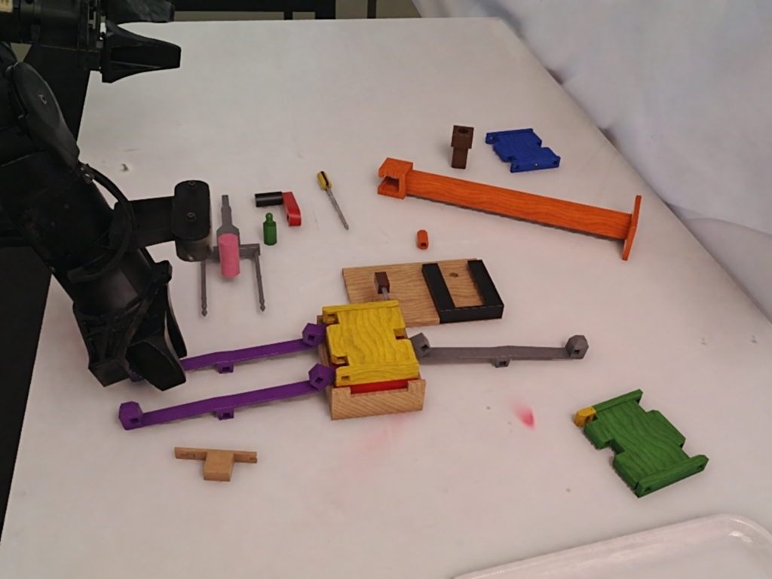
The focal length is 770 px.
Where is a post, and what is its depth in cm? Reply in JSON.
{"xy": [464, 191], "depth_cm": 88.8}
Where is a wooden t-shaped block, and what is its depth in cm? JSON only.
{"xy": [220, 459], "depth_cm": 58.9}
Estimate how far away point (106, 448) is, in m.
0.61
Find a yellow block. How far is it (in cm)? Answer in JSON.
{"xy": [372, 350], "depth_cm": 63.9}
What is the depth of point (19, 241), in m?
0.82
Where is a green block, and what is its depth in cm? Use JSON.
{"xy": [645, 467], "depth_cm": 60.5}
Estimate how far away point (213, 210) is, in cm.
87.6
